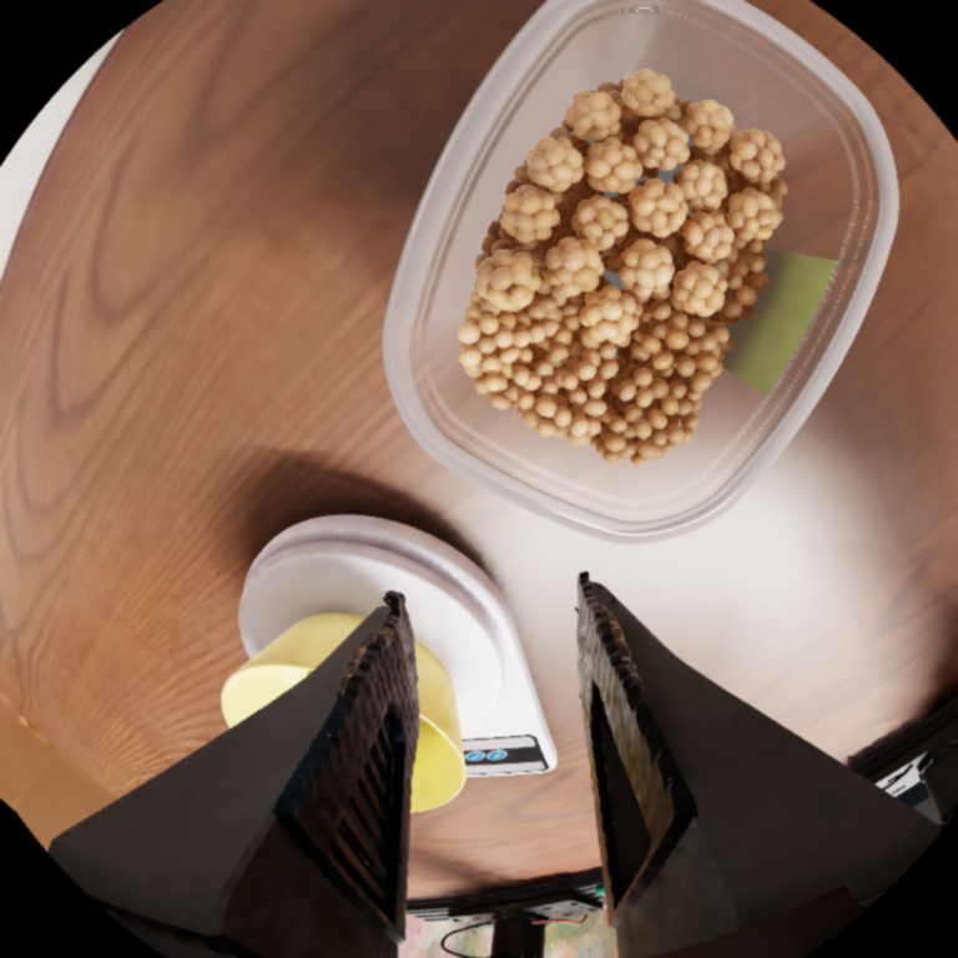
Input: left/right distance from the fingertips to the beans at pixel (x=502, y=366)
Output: right: 0.4 cm
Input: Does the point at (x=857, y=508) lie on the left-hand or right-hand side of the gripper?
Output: right
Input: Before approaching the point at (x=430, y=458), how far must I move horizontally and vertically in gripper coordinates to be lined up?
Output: left: 2.5 cm / down: 2.1 cm
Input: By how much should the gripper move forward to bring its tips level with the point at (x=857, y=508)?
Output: 10.2 cm
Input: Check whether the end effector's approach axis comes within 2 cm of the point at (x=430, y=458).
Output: no
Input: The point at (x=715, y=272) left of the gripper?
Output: no
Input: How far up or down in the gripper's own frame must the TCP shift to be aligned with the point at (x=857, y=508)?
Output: down: 3.6 cm
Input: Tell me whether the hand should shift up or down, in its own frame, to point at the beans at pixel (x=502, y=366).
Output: up
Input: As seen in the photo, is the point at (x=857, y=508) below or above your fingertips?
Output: above
